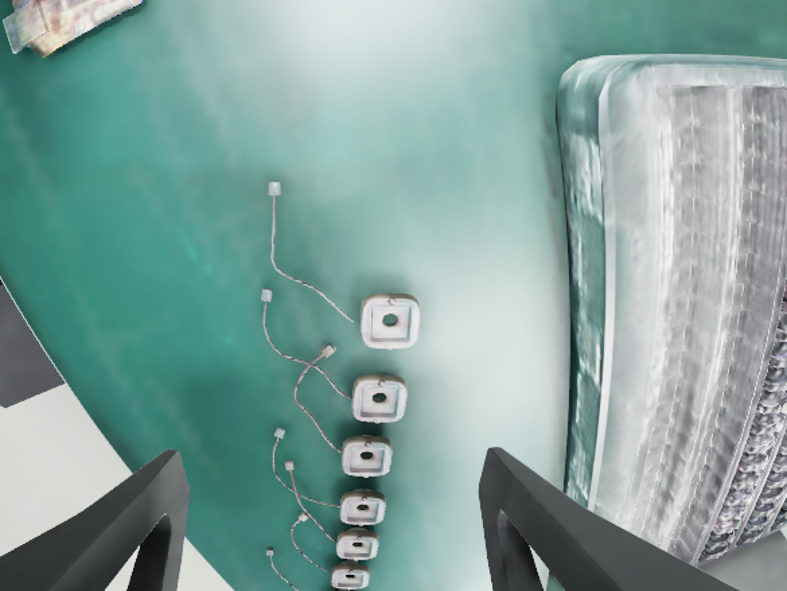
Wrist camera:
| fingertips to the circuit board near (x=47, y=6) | Left: 11 centimeters, up: 13 centimeters, forward: 11 centimeters. |
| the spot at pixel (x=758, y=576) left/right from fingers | Right: 29 centimeters. |
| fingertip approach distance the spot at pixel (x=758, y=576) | 4 centimeters. |
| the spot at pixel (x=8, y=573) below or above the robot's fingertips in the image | Below. |
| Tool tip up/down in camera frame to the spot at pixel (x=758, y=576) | Down. |
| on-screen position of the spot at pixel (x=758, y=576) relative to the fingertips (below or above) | Below. |
